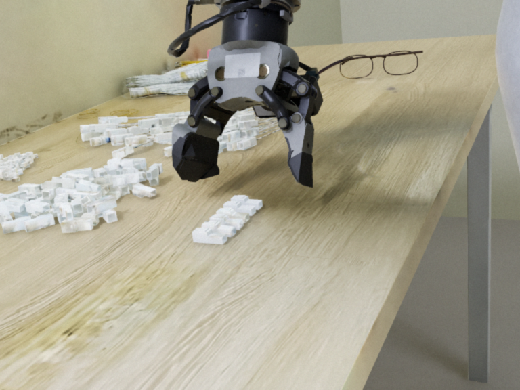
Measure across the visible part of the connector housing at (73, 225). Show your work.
Physical size ≈ 2.7 cm
Edges: (61, 226), (92, 224)
Size in pixels = √((92 − 61)² + (226 − 224)²) = 31 px
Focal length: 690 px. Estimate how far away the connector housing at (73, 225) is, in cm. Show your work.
Depth = focal length × physical size ÷ size in pixels = 690 × 2.7 ÷ 31 = 60.1 cm
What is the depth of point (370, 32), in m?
2.24
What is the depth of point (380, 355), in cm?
162.2
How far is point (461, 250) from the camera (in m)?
2.09
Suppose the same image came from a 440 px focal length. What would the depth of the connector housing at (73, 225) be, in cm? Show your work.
Depth = focal length × physical size ÷ size in pixels = 440 × 2.7 ÷ 31 = 38.3 cm
